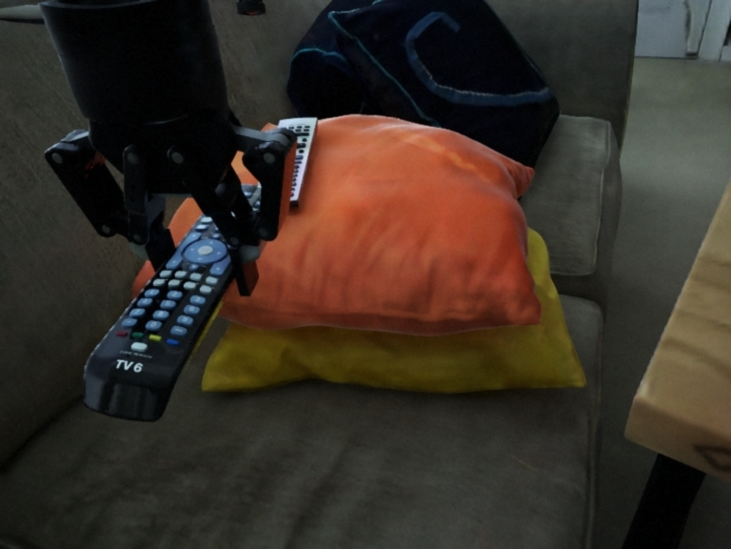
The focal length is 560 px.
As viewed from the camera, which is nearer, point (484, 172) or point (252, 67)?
point (484, 172)

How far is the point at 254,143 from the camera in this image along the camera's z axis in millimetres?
296

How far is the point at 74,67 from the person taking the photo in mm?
254

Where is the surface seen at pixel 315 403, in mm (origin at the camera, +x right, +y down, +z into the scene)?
(-57, 147, 641)

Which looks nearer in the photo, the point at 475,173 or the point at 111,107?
the point at 111,107

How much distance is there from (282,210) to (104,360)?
0.121 metres

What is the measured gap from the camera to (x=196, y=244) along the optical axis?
0.360 metres

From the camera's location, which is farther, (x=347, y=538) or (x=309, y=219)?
(x=309, y=219)

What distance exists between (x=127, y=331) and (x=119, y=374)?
0.028m

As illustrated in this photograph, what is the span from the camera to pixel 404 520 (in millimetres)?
516

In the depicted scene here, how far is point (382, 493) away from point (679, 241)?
1497 mm

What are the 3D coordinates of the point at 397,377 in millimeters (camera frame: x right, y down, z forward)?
(36, 116, 631)

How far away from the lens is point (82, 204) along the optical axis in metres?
0.327

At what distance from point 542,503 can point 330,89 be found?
0.681m

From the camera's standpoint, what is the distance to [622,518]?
100.5 cm

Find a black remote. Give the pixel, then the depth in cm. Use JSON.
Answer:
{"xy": [173, 294], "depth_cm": 32.0}

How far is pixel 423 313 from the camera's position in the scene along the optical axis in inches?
21.44

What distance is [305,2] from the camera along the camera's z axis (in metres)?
1.072
